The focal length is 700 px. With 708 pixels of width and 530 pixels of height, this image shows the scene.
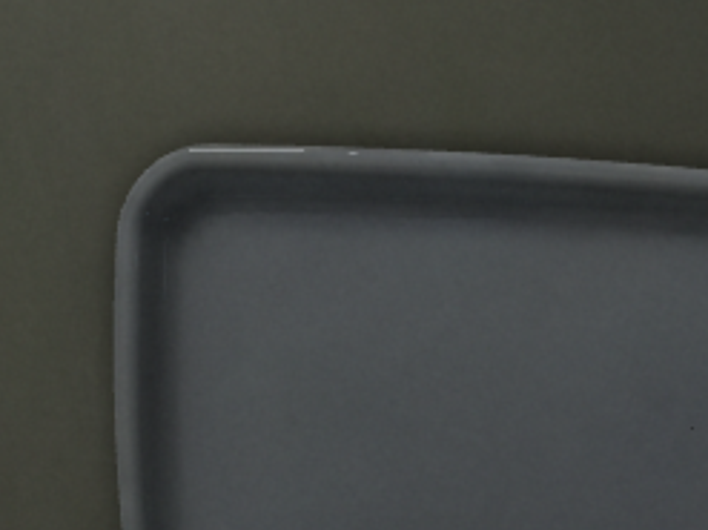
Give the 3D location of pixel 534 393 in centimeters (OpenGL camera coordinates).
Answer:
(5.7, -4.2, -21.7)

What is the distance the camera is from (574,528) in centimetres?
21.6

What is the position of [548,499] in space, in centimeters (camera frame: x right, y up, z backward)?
(6.3, -7.8, -21.7)

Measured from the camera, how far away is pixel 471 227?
219 mm

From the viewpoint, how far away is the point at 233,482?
0.235 meters

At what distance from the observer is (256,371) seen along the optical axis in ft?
0.760

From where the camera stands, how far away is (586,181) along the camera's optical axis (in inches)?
8.01

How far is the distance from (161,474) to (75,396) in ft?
0.146

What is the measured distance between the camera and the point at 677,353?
0.209 meters

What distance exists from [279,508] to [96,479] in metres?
0.074

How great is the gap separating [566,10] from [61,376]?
222 millimetres

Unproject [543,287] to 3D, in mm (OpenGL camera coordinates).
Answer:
(59, -7, -216)

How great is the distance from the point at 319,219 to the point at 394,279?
0.031 metres

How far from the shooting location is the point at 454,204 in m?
0.218

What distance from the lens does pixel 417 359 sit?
223 millimetres

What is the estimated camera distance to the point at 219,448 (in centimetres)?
23.5
